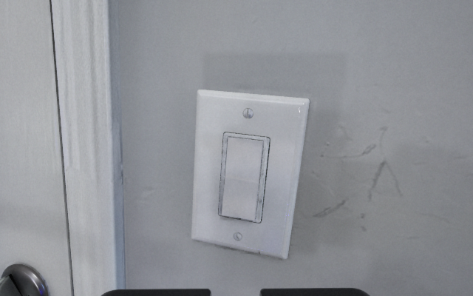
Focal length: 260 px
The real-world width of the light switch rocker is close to 0.026m.
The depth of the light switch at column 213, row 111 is 0.188m.
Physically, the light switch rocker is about 0.060m in length.
